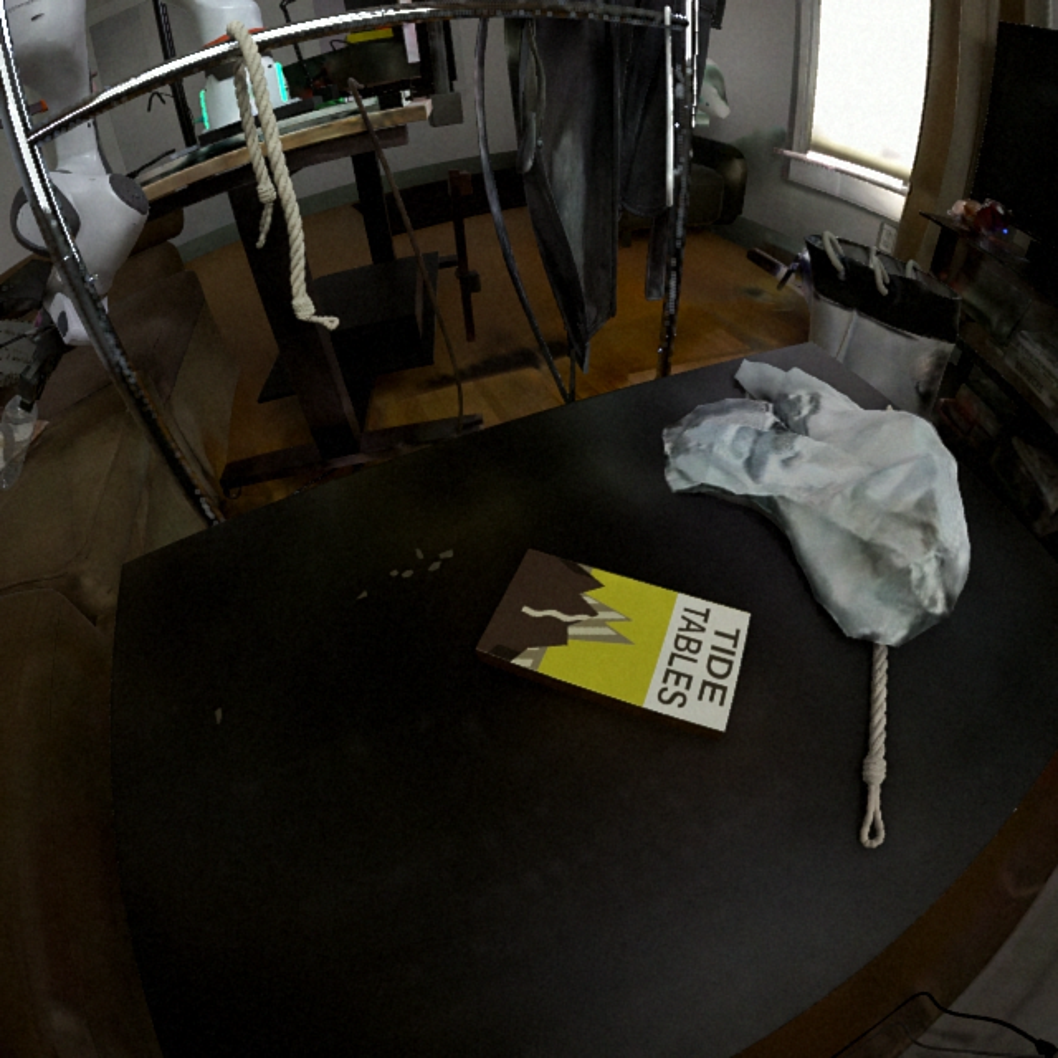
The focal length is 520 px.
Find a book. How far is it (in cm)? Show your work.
Position in the image: (653, 658)
Edges: (497, 607), (737, 678)
Apparent span = √((737 − 497)² + (678 − 607)²) = 250 px
Real span ≈ 17.1 cm
Distance from the camera = focal length × real span ÷ apparent span = 520 × 17.1 ÷ 250 = 35.6 cm
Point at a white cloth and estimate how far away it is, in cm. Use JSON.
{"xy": [873, 559], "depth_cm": 33.0}
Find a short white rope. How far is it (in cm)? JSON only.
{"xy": [876, 749], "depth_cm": 27.3}
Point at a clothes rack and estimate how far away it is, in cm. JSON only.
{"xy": [199, 496], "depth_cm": 48.5}
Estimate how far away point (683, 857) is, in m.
0.258
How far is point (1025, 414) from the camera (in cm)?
82.6
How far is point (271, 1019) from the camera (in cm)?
18.9
